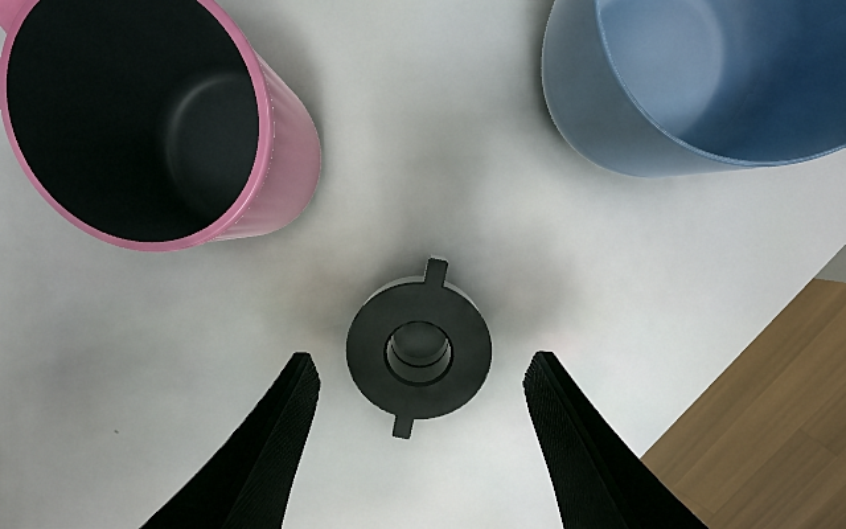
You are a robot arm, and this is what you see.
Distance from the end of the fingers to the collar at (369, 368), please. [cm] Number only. 3.4
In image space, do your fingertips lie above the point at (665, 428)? yes
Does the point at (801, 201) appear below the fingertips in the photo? no
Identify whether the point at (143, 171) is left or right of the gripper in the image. left
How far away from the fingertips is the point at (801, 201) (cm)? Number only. 20.9
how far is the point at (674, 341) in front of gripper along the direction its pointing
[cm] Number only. 3.3
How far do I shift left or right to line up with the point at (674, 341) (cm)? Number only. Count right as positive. +13.9
